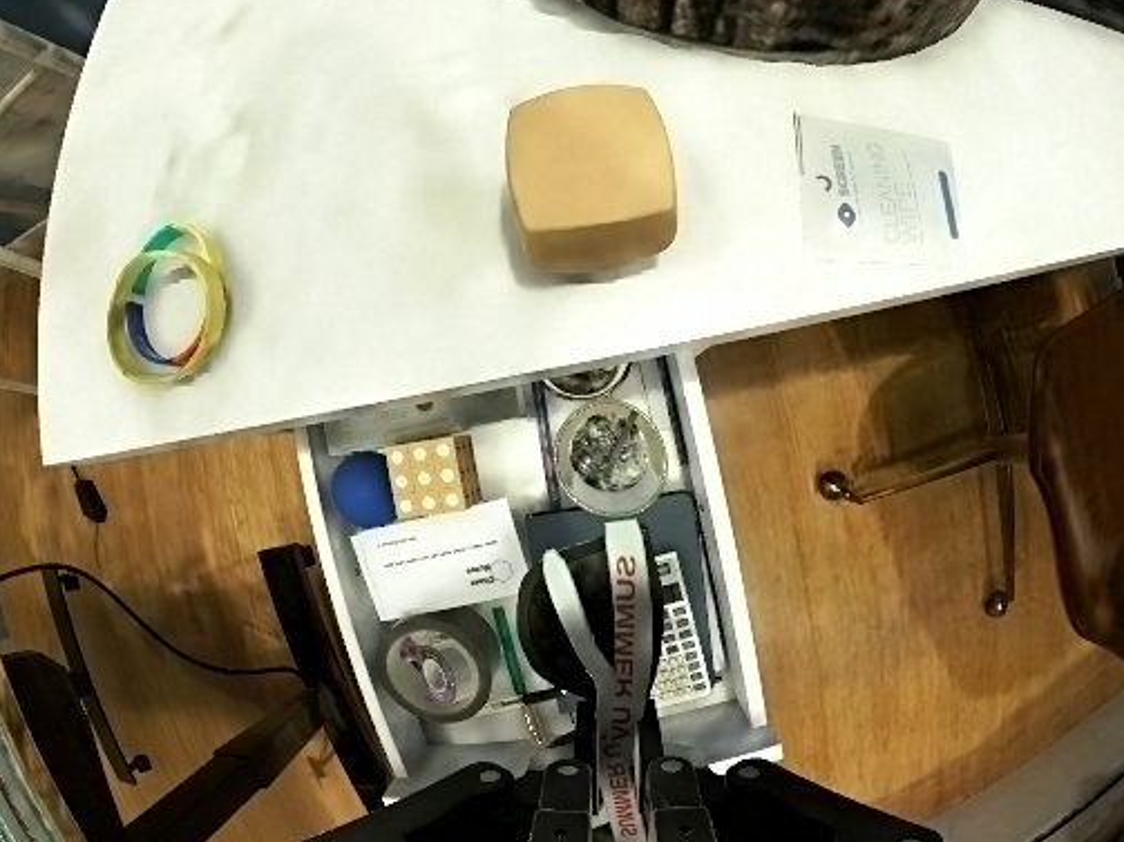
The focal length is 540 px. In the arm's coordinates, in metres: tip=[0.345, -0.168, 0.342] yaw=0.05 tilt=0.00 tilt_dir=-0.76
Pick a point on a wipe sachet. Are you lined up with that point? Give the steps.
Wipe sachet: pixel (865, 202)
Spot straight below the gripper: (609, 555)
Gap right in the image ≈ 0.106 m
Gap up in the image ≈ 0.193 m
Image right, in the arm's axes = (cos(yaw), sin(yaw)) = (cos(0.05), sin(0.05)) = (0.999, 0.050)
Image up, in the arm's axes = (-sin(yaw), cos(yaw)) = (-0.050, 0.999)
Move = gap right × image right + gap up × image up = 0.106 × (0.999, 0.050) + 0.193 × (-0.050, 0.999) = (0.096, 0.198) m
Goal = tip + move = (0.345, -0.168) + (0.096, 0.198) = (0.441, 0.030) m
Distance to move = √(0.096² + 0.198²) = 0.220 m
Lined up (within 0.02 m)? 0.220 ≥ 0.02, so no
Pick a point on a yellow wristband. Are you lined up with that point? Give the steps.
Yellow wristband: pixel (124, 289)
Spot straight below the gripper: (609, 555)
Gap right in the image ≈ -0.230 m
Gap up in the image ≈ 0.155 m
Image right, in the arm's axes = (cos(yaw), sin(yaw)) = (cos(0.05), sin(0.05)) = (0.999, 0.050)
Image up, in the arm's axes = (-sin(yaw), cos(yaw)) = (-0.050, 0.999)
Move = gap right × image right + gap up × image up = -0.230 × (0.999, 0.050) + 0.155 × (-0.050, 0.999) = (-0.238, 0.143) m
Goal = tip + move = (0.345, -0.168) + (-0.238, 0.143) = (0.107, -0.025) m
Distance to move = √((-0.238)² + 0.143²) = 0.278 m
Lined up (within 0.02 m)? 0.278 ≥ 0.02, so no
